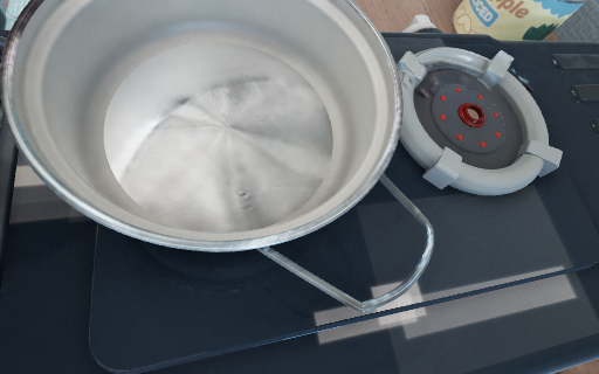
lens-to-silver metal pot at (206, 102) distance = 11.6 cm.
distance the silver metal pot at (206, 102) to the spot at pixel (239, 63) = 2.2 cm.
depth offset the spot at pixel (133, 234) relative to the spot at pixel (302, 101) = -6.0 cm.
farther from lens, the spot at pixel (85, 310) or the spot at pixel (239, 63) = The spot at pixel (239, 63).
